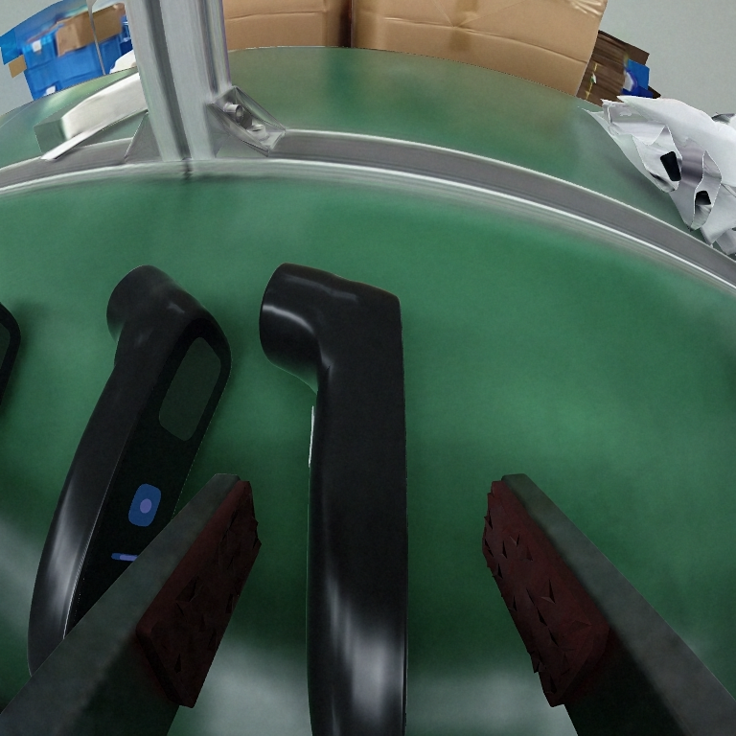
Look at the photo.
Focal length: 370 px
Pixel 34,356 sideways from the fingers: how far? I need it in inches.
left 6.3 in
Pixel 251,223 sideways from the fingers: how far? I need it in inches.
left 2.4 in
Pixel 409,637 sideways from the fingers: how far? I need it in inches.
right 0.5 in
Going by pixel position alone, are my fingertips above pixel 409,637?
yes
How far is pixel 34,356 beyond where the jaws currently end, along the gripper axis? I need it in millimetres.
64 mm
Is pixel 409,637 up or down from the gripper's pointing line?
down
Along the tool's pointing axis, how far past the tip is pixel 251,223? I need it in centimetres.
12.0 cm
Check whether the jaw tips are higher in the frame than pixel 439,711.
yes
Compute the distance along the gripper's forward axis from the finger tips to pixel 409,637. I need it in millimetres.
15 mm
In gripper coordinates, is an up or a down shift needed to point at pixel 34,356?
up
